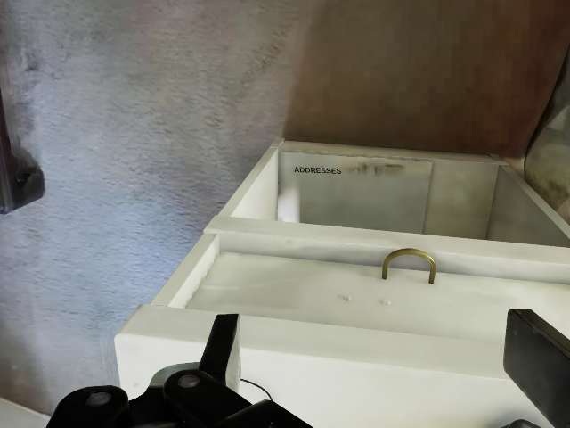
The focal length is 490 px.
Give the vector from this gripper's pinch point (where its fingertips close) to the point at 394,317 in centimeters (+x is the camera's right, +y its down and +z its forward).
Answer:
(6.9, 5.5, 26.4)

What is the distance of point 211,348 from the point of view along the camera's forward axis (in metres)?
0.131

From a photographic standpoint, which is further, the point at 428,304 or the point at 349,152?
the point at 349,152

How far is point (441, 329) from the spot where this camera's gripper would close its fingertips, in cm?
27.9

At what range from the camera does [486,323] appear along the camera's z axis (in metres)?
0.430

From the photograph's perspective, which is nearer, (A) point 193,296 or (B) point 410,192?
(A) point 193,296

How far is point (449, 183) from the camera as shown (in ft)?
2.912

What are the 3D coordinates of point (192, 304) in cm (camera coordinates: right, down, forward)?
(-8.4, 8.3, 44.4)

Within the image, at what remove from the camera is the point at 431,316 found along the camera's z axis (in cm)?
43.8

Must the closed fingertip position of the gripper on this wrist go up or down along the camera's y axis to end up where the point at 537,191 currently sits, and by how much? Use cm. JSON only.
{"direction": "up", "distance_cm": 7.3}

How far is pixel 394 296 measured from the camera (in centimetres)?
46.7

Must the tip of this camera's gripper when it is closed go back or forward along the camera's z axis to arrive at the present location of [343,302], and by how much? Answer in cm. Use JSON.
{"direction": "forward", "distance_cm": 28.5}

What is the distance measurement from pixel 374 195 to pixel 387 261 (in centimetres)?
43.7

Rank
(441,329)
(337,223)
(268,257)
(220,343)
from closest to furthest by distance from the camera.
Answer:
(220,343), (441,329), (268,257), (337,223)

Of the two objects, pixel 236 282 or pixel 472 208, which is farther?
pixel 472 208

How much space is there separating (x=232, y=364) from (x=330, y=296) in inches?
13.43

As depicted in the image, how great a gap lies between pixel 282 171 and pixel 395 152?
0.218 metres

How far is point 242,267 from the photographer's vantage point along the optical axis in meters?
0.513

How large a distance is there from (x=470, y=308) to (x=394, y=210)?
0.477m

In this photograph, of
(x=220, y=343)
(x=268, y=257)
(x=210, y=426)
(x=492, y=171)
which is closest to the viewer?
(x=210, y=426)

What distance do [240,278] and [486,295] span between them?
24.3 cm

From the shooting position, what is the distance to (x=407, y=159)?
34.76 inches

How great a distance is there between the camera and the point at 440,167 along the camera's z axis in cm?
87.9

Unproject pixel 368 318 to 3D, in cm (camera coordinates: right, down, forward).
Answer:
(7.4, 9.3, 43.1)

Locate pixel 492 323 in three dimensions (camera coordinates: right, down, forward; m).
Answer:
(0.183, 0.097, 0.430)

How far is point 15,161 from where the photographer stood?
1027 millimetres

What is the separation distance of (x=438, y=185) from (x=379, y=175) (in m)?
0.109
